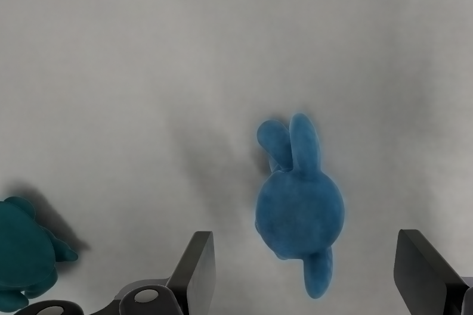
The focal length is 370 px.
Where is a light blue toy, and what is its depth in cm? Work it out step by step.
Position in the image: (314, 224)
Edges: (255, 204), (344, 206)
Size in the image = sqrt((344 - 255)**2 + (206 - 204)**2) = 89 px
Real size ~ 3.5 cm
Depth = focal length * real size / size in the image = 370 * 3.5 / 89 = 14.6 cm
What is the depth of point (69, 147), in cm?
21.7
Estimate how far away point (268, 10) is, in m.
0.191
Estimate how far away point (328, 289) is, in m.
0.253
